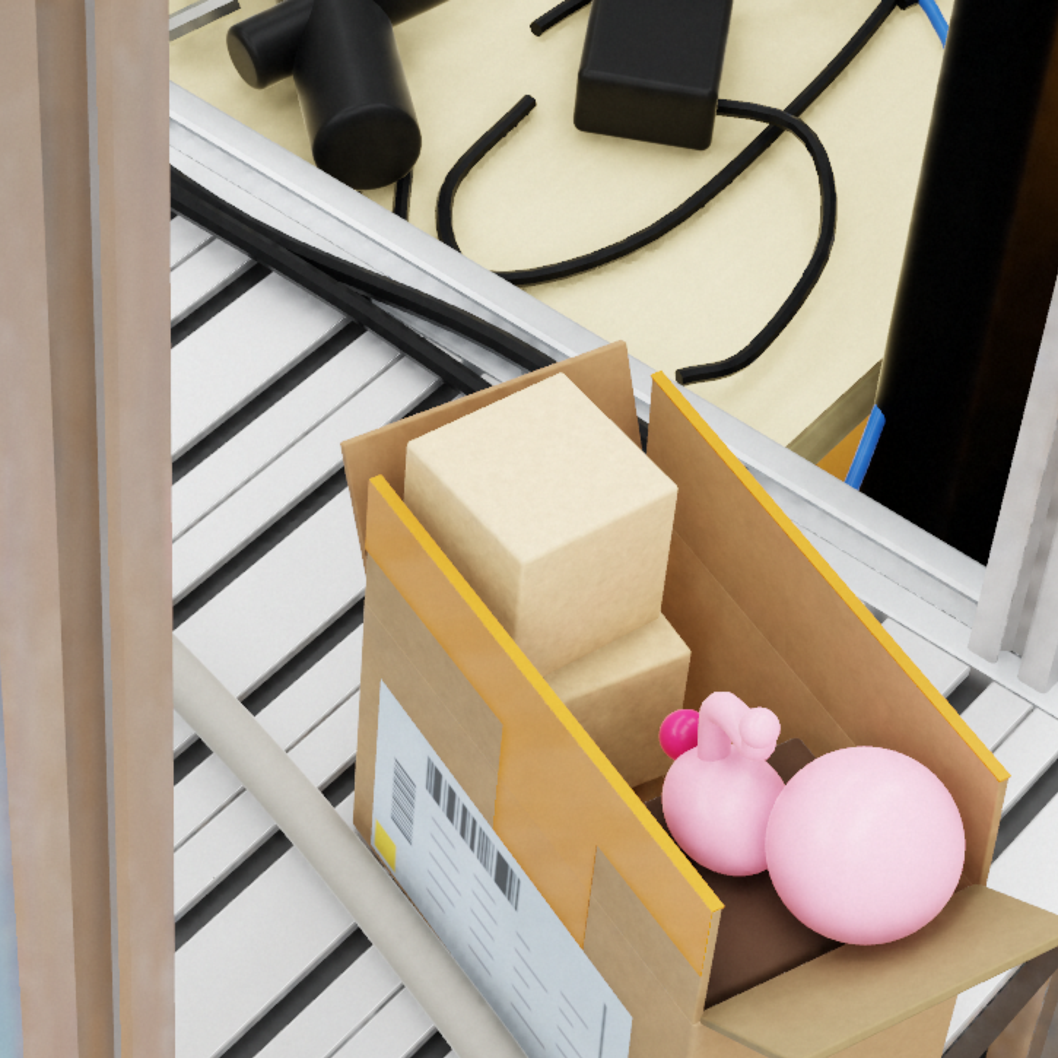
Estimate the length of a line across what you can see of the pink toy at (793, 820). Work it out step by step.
Physical size ~ 8.2 cm
Edge pixels: (666, 775), (958, 879)
Apparent size = sqrt((958 - 666)**2 + (879 - 775)**2) = 310 px
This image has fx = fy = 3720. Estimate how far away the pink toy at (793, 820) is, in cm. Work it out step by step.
Depth = focal length * physical size / apparent size = 3720 * 8.2 / 310 = 98.4 cm
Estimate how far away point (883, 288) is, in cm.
130.0
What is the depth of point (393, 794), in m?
1.042
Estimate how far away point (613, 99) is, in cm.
131.1
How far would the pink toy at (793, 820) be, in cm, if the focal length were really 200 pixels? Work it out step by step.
Depth = focal length * physical size / apparent size = 200 * 8.2 / 310 = 5.3 cm
